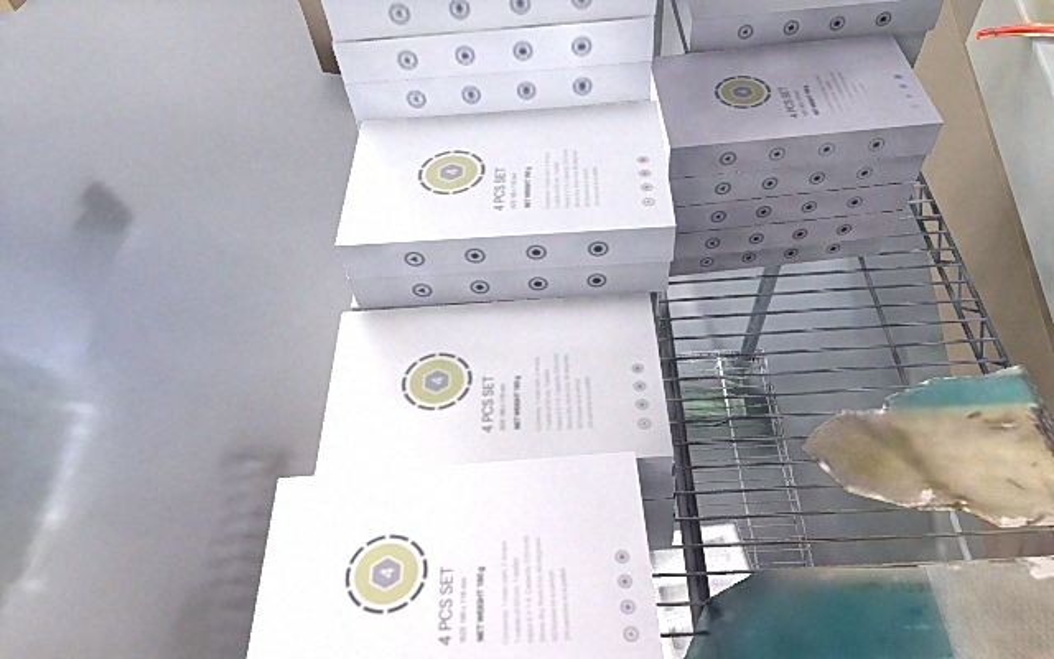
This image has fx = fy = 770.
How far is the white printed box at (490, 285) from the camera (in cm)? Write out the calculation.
Real size ~ 19.1 cm
Opposite edges: (352, 293), (668, 276)
Size in the image = sqrt((668 - 352)**2 + (293 - 276)**2) = 316 px
Depth = focal length * real size / size in the image = 770 * 19.1 / 316 = 46.5 cm
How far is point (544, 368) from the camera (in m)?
0.443
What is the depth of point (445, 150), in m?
0.480
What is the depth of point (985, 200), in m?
1.188
